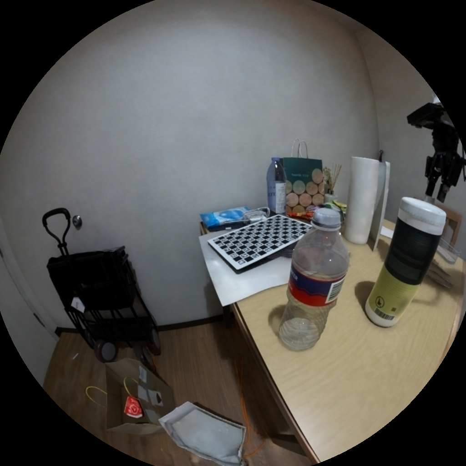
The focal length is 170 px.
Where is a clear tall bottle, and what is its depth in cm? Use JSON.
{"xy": [274, 199], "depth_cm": 63.3}
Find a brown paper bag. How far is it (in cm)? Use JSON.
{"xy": [146, 399], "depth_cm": 35.0}
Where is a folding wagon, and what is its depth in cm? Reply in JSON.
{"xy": [108, 286], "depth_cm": 57.5}
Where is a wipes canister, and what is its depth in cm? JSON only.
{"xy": [397, 277], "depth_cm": 15.9}
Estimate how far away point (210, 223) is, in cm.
65.7
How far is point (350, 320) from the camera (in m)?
0.223
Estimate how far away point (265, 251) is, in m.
0.423
